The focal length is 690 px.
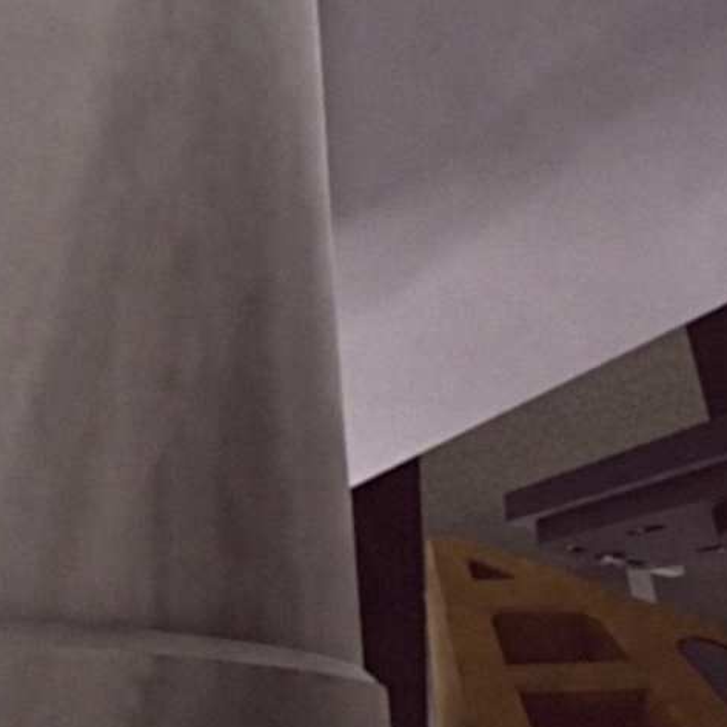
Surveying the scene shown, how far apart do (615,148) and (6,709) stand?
12.3cm

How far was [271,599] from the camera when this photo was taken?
1.36 inches

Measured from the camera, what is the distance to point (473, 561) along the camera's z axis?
0.272ft

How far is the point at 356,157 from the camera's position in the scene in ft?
0.41

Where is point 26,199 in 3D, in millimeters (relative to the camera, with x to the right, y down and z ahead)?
(-20, -10, 40)

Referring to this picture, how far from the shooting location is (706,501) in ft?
0.74

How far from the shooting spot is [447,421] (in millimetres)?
229

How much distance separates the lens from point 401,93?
0.367 ft

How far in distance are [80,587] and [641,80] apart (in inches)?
4.39

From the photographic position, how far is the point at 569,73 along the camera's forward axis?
10.8 centimetres

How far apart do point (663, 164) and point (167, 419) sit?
117 mm

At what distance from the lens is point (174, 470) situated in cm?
3.4

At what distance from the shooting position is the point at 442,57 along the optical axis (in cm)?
10.6

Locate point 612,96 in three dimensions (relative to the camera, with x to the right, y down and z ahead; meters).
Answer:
(0.041, -0.044, 0.112)

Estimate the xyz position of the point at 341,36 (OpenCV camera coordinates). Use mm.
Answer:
(-3, -50, 103)

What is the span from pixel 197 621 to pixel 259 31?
46 mm

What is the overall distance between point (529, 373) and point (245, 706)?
0.578 ft
